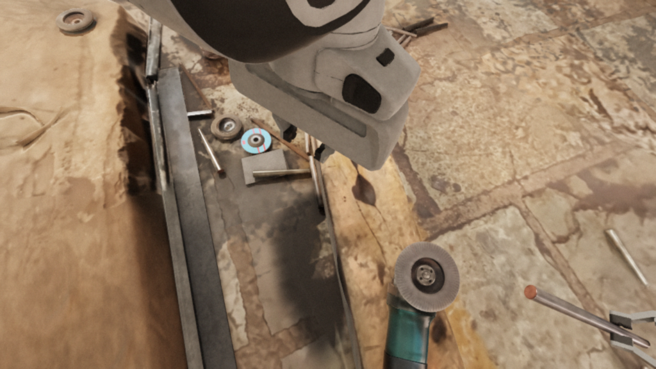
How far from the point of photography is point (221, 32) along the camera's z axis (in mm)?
75

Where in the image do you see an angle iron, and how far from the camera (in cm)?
(173,216), 55.8 cm

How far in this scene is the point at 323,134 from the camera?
0.807 feet

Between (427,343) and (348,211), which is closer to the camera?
(427,343)

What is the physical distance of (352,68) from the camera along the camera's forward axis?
6.28 inches

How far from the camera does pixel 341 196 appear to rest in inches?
19.15

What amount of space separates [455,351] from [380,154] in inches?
15.77

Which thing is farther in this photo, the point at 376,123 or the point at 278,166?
the point at 278,166

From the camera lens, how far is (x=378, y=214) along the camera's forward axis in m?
0.480

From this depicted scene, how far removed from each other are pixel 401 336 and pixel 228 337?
0.366 metres

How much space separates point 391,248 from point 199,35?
1.471 ft

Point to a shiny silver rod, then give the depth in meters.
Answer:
[528,291], 0.313 meters

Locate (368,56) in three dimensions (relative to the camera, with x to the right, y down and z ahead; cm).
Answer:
(2.9, -9.2, 16.7)

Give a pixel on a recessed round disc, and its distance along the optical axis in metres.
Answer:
(68,18), 0.636 metres

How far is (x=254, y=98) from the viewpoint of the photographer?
265 mm

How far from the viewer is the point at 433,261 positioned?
0.358m

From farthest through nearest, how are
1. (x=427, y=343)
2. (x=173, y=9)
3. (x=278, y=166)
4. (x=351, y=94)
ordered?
(x=278, y=166) > (x=427, y=343) > (x=351, y=94) > (x=173, y=9)

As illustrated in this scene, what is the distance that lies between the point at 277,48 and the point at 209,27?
0.024m

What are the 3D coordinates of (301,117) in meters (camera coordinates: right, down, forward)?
(-0.028, -0.071, 0.246)

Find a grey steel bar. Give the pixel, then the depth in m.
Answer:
(220, 356), 0.480 m

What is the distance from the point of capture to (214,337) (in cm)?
49.1
